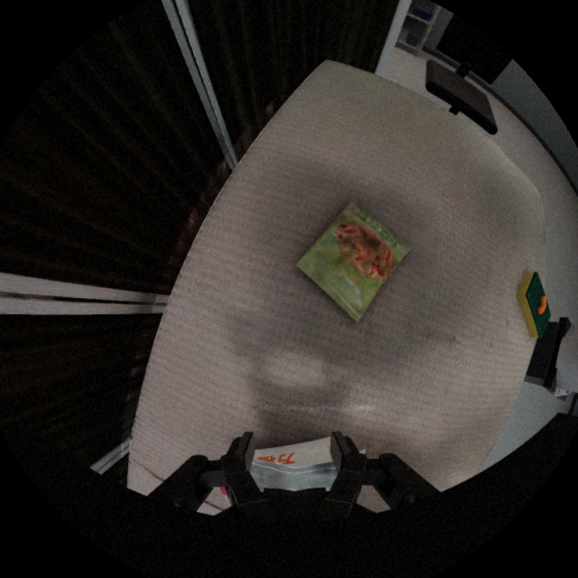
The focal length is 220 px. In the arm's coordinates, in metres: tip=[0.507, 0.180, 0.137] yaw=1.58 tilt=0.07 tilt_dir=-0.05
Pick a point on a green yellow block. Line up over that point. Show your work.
Green yellow block: at (526, 299)
Where the gripper would land: (291, 401)
Offset right in the picture ≈ 0.388 m
Offset up in the picture ≈ 0.108 m
Picture right, in the arm's axes = (cos(yaw), sin(yaw)) = (cos(1.58), sin(1.58)) = (-0.009, 1.000)
Picture up, in the arm's axes = (-sin(yaw), cos(yaw)) = (-1.000, -0.009)
Move = offset right · picture right + offset up · picture up = 0.388 · (-0.009, 1.000) + 0.108 · (-1.000, -0.009) = (-0.111, 0.387) m
Goal = tip + move = (0.507, 0.180) + (-0.111, 0.387) = (0.396, 0.567) m
Distance to move = √((-0.111)² + 0.387²) = 0.403 m
Lined up before the move (within 0.02 m)? 0.403 ≥ 0.02, so no
